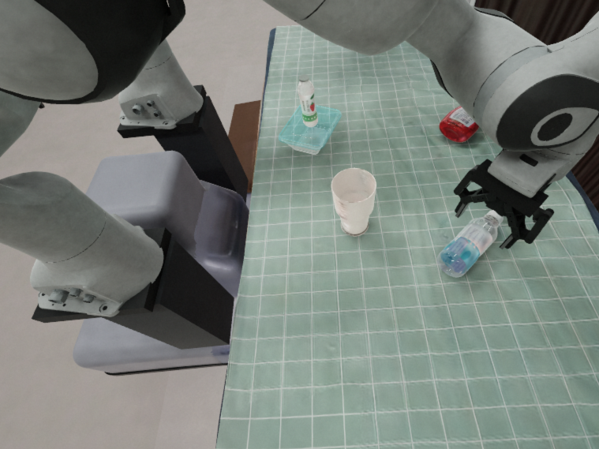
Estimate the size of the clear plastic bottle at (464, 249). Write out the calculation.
Physical size: about 14.1 cm
Endpoints: (444, 271), (495, 218)
Apparent size = sqrt((495 - 444)^2 + (271 - 218)^2) = 74 px
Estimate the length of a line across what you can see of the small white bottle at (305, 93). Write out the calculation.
Physical size: about 11.6 cm
Endpoints: (303, 75), (310, 127)
Apparent size = sqrt((310 - 303)^2 + (127 - 75)^2) = 52 px
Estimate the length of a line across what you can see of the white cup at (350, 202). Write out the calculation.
Physical size: about 7.1 cm
Endpoints: (334, 202), (373, 202)
Apparent size = 373 - 334 = 39 px
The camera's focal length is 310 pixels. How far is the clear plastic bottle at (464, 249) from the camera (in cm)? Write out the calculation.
Depth = focal length * physical size / apparent size = 310 * 14.1 / 74 = 59.1 cm
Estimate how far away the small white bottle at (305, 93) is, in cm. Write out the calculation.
Depth = focal length * physical size / apparent size = 310 * 11.6 / 52 = 69.2 cm
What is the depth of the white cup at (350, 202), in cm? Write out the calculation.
Depth = focal length * physical size / apparent size = 310 * 7.1 / 39 = 56.4 cm
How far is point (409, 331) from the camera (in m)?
0.524
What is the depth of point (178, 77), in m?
0.778
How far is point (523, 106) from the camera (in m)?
0.293
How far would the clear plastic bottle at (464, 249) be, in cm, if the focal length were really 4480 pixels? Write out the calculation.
Depth = focal length * physical size / apparent size = 4480 * 14.1 / 74 = 853.6 cm
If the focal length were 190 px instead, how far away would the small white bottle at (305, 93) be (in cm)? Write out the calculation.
Depth = focal length * physical size / apparent size = 190 * 11.6 / 52 = 42.4 cm
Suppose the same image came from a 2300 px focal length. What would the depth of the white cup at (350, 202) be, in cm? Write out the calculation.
Depth = focal length * physical size / apparent size = 2300 * 7.1 / 39 = 418.7 cm
